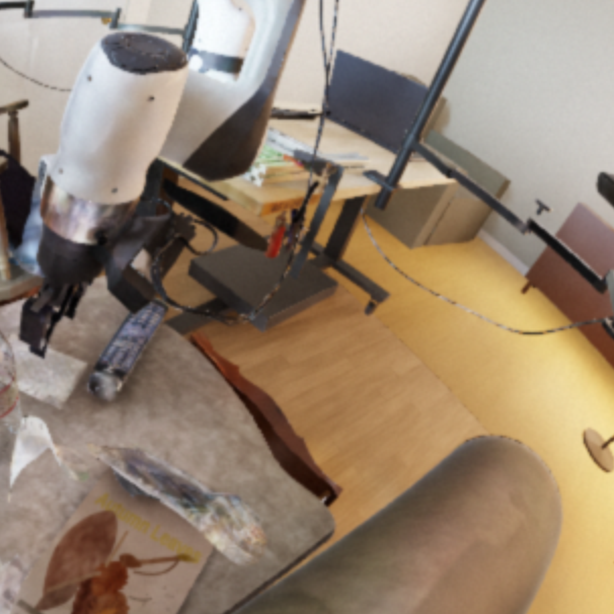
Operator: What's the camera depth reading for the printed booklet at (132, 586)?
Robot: 361 mm
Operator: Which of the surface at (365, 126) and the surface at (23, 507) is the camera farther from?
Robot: the surface at (365, 126)
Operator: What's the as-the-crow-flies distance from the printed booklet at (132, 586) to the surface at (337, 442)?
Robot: 1049 mm
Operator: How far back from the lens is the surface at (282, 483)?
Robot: 538 mm
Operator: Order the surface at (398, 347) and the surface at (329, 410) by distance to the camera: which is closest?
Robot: the surface at (329, 410)
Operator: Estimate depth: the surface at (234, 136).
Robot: 397 mm
